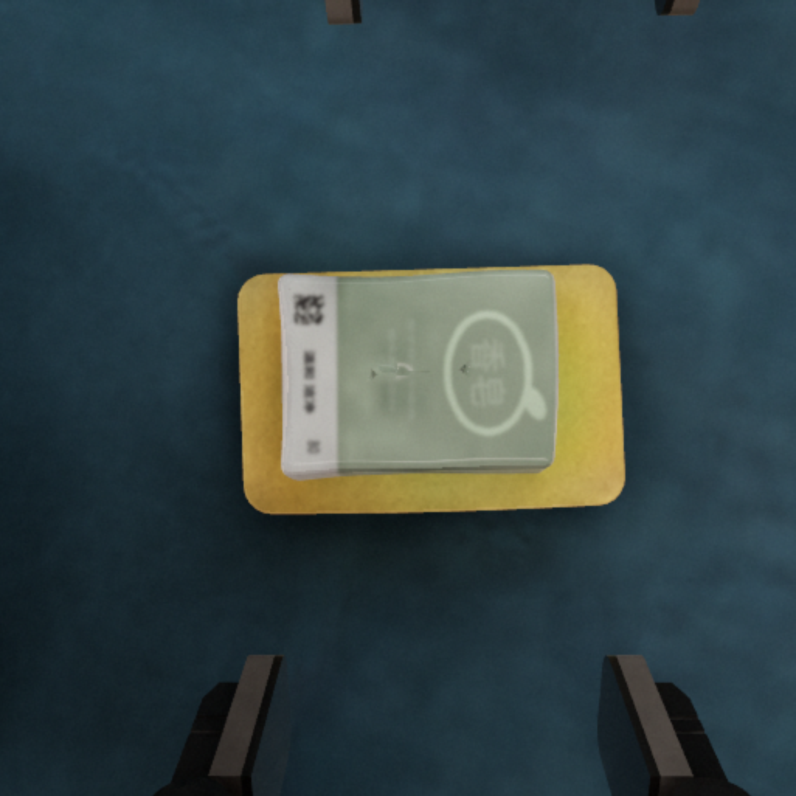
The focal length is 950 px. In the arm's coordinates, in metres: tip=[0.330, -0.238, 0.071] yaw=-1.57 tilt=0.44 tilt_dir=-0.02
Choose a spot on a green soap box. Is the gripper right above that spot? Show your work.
Green soap box: pixel (432, 373)
Spot straight below the gripper: (431, 637)
Offset right in the image ≈ -0.002 m
Offset up in the image ≈ 0.074 m
Image right, in the arm's axes = (cos(yaw), sin(yaw)) = (cos(-1.57), sin(-1.57)) = (0.001, -1.000)
Image up, in the arm's axes = (-sin(yaw), cos(yaw)) = (1.000, 0.001)
Move = offset right × image right + offset up × image up = -0.002 × (0.001, -1.000) + 0.074 × (1.000, 0.001) = (0.074, 0.002) m
Target = tip + move = (0.330, -0.238) + (0.074, 0.002) = (0.404, -0.236) m
Distance to move = √(0.074² + 0.002²) = 0.074 m
Lined up (within 0.02 m)? 0.074 ≥ 0.02, so no
